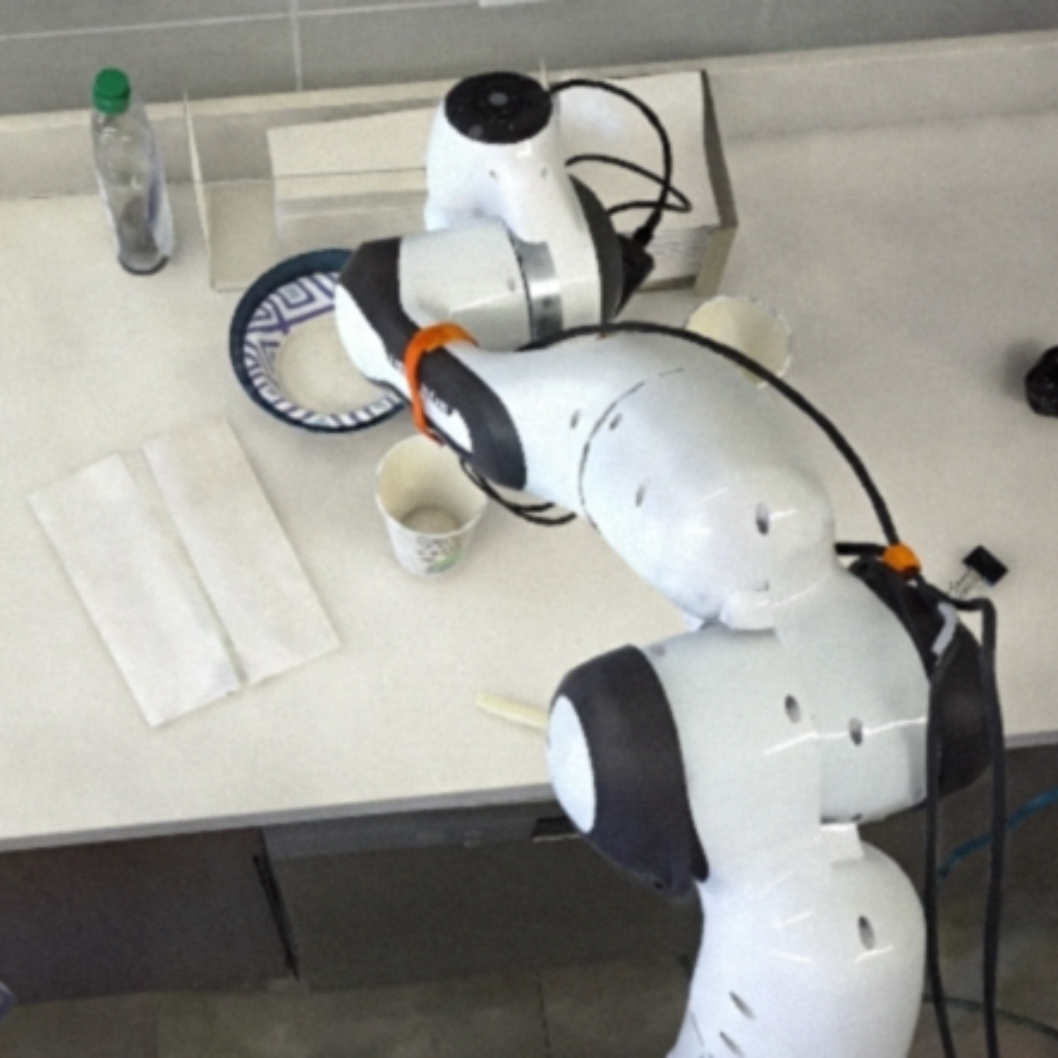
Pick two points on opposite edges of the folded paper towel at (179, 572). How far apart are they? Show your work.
Real span ≈ 16.9 cm
Opposite edges: (92, 617), (277, 522)
Span in the image = √((277 - 92)² + (617 - 522)²) = 208 px
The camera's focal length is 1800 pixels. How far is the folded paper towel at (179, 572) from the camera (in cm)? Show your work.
Depth = focal length × real span / span in the image = 1800 × 16.9 / 208 = 146.2 cm
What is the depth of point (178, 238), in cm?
161.6
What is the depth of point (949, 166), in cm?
165.9
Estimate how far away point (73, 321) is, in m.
1.578
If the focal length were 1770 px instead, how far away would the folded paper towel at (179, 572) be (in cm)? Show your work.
Depth = focal length × real span / span in the image = 1770 × 16.9 / 208 = 143.8 cm
